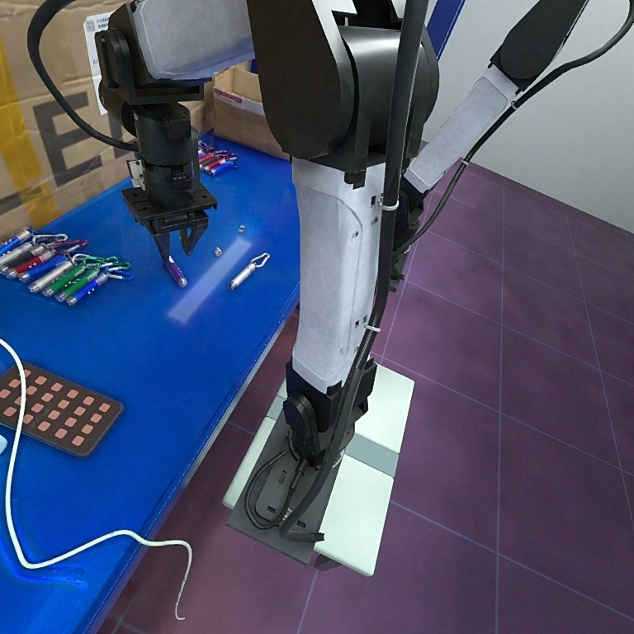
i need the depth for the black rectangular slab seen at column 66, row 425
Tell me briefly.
Close to 0.404 m.

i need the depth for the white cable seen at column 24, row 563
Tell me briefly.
Close to 0.332 m.

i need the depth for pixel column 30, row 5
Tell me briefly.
Close to 0.427 m.

